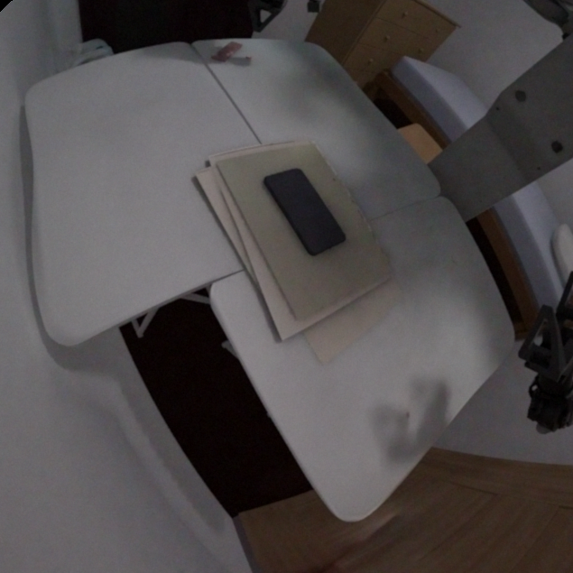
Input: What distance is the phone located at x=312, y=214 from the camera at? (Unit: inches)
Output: approx. 15.5 inches
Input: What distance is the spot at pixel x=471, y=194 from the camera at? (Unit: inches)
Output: approx. 22.7 inches
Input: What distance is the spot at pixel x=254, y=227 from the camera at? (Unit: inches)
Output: approx. 14.4 inches
